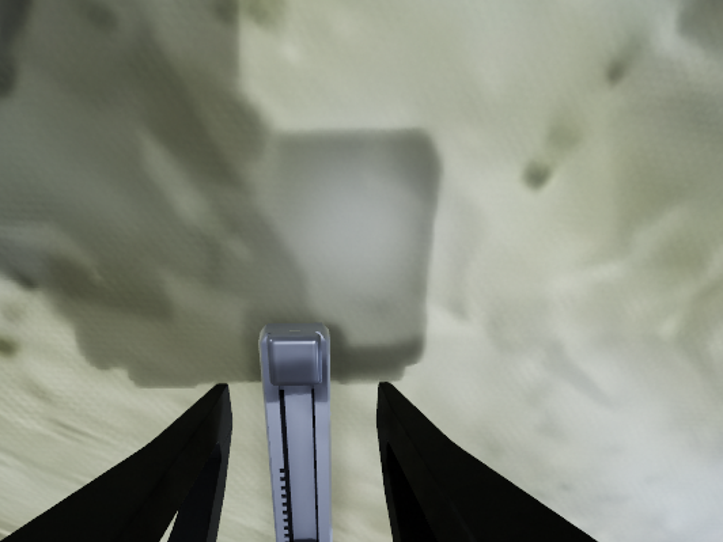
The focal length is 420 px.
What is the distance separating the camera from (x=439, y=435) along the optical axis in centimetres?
8.1

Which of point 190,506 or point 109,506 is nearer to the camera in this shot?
point 109,506

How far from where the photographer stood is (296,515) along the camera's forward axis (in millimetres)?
153

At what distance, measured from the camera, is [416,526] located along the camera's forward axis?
0.09 m

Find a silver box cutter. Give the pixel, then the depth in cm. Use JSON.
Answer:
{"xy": [284, 368], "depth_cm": 12.3}

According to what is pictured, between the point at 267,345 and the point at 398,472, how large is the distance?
1.91 inches

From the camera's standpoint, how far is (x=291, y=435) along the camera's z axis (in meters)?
0.14

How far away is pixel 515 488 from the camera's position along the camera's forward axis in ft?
0.21

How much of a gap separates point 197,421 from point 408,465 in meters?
0.04

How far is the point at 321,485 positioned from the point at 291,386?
1.59 inches

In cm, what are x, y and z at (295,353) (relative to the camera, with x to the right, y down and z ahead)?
(-1.9, 2.5, 12.1)

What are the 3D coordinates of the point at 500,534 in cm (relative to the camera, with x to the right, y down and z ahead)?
(1.7, 3.3, 5.5)

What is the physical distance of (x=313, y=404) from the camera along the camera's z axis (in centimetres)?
13.4

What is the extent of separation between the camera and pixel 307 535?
158 millimetres

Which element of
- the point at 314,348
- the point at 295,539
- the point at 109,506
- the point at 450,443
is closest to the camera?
the point at 109,506

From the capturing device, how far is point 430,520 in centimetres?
6.9

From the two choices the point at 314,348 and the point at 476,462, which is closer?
the point at 476,462

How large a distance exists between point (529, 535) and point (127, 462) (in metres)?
0.06
